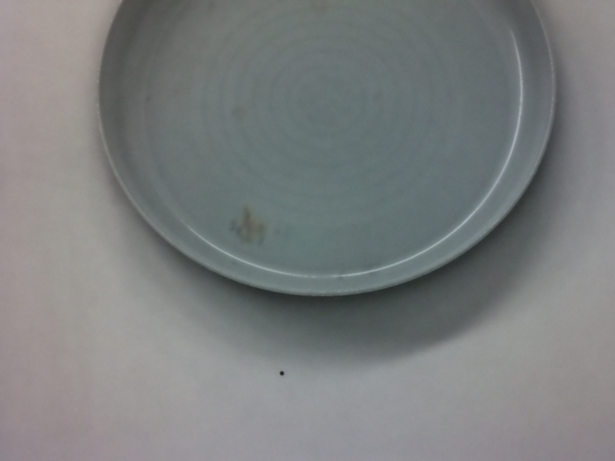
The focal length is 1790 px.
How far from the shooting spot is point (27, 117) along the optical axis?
2.426 ft

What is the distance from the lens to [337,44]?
0.743 m

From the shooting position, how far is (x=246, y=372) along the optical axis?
2.280 feet

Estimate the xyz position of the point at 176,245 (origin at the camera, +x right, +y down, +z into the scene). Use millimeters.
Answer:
(-50, 6, 691)

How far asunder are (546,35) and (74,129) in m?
0.196

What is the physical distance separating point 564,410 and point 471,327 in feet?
0.159

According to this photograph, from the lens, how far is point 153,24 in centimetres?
74.8

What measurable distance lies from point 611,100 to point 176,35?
182mm

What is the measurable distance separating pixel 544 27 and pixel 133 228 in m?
0.184

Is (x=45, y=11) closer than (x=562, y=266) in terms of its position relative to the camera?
No

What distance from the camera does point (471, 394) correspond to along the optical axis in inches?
27.10

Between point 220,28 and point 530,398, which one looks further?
point 220,28

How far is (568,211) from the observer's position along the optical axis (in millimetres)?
715

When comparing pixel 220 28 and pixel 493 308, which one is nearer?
pixel 493 308

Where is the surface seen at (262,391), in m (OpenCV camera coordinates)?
(-0.017, 0.062, 0.692)

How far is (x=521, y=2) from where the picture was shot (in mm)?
732

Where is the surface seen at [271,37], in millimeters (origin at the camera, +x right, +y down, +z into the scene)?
(-15, -80, 745)

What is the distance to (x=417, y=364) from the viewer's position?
0.694 meters

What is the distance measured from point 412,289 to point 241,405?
81mm

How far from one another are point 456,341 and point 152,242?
12.7cm

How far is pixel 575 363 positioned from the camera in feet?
2.268
